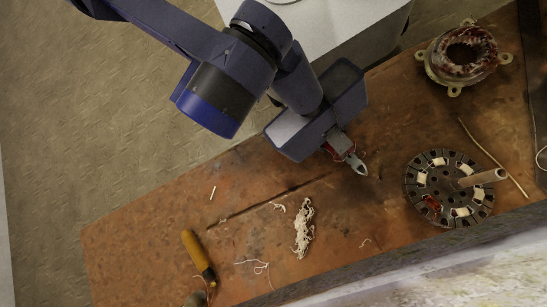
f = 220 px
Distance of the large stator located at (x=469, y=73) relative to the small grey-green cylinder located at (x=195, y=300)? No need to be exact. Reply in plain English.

About 27 inches, straight-line.

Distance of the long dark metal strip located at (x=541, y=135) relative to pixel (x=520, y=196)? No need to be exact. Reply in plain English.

About 4 inches, straight-line.

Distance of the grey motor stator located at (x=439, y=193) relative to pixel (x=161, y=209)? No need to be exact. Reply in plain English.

About 24 inches, straight-line.

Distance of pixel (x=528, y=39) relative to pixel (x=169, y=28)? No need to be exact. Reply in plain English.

About 22 inches, straight-line.

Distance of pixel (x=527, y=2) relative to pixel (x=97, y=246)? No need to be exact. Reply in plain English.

About 44 inches, straight-line.

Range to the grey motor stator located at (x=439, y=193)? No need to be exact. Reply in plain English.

Roughly 15 inches from the viewpoint.

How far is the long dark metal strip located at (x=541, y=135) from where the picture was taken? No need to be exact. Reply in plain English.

That's 14 inches.

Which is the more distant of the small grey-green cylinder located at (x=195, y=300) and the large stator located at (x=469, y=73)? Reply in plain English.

That's the small grey-green cylinder.

